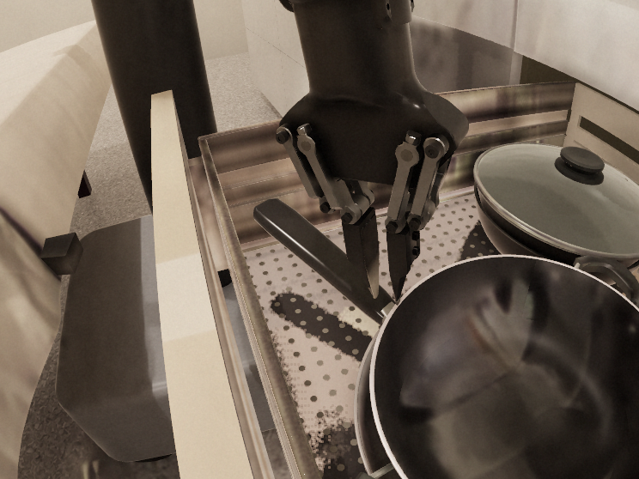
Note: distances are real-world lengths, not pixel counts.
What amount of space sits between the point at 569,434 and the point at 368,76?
0.279 metres

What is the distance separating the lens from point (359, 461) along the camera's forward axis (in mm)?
262

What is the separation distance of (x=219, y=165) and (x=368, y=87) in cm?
23.2

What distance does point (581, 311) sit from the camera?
0.299 metres

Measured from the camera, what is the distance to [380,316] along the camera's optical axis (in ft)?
1.046

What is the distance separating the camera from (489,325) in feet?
1.074

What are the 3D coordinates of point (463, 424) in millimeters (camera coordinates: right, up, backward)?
(105, -130, -272)

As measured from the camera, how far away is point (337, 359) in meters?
0.330

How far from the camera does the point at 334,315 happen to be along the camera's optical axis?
367mm

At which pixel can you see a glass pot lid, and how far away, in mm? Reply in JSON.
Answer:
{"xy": [623, 219], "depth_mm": 327}

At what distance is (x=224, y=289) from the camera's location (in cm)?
69.2

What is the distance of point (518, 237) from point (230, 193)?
26.8cm

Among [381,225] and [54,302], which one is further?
[381,225]

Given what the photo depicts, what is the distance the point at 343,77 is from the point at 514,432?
259 mm

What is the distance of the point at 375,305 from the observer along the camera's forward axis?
1.058 feet

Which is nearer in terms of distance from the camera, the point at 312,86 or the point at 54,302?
the point at 312,86

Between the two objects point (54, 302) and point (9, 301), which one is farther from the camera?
point (54, 302)

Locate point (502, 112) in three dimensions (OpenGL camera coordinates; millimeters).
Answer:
(211, 144, -446)
